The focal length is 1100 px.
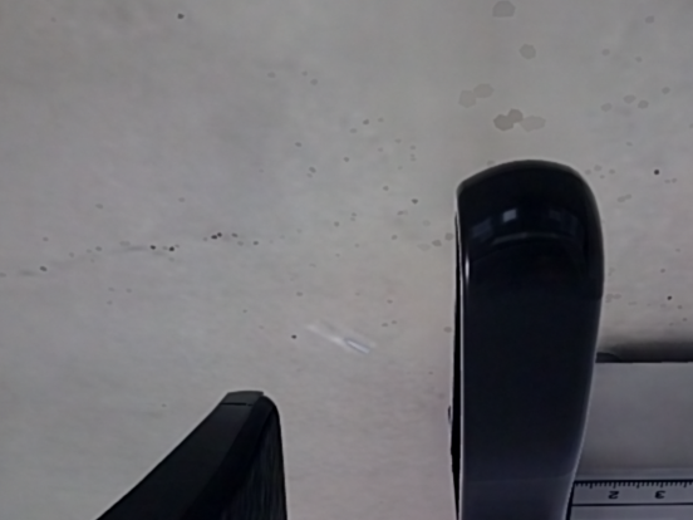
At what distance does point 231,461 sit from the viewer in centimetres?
10.0

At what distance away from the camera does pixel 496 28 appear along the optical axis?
7.56 inches

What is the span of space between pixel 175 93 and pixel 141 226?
36mm

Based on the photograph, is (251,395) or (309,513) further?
(309,513)

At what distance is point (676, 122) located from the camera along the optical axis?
204 millimetres

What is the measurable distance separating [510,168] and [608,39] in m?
0.064

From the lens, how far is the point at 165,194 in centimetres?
22.5

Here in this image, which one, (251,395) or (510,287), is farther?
(510,287)

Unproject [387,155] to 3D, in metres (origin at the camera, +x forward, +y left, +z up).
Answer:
(0.214, -0.008, 0.020)

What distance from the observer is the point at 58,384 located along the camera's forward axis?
27.2 cm

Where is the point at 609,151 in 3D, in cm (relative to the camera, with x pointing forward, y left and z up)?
(21.0, -5.1, 2.1)

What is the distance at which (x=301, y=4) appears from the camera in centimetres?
19.2

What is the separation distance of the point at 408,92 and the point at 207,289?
0.070 metres

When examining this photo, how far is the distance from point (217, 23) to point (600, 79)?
0.227 feet

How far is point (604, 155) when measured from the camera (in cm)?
21.1

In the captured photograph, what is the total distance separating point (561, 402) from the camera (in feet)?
0.501
